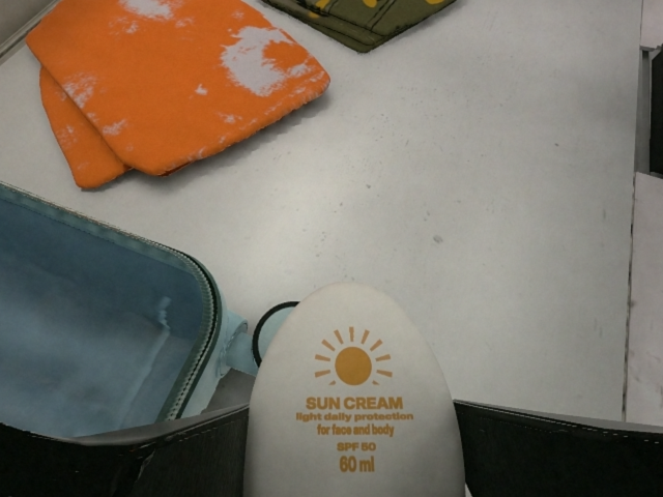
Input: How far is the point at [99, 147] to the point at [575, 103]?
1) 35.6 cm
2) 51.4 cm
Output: 2
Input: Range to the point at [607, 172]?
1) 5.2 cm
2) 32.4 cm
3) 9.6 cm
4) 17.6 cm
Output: 2
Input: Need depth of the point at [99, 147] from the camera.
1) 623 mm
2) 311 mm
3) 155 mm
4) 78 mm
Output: 2
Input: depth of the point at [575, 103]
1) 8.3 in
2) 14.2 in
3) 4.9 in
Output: 2
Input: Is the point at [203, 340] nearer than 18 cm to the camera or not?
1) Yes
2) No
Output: 1
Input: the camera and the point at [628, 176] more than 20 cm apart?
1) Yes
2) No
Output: 1
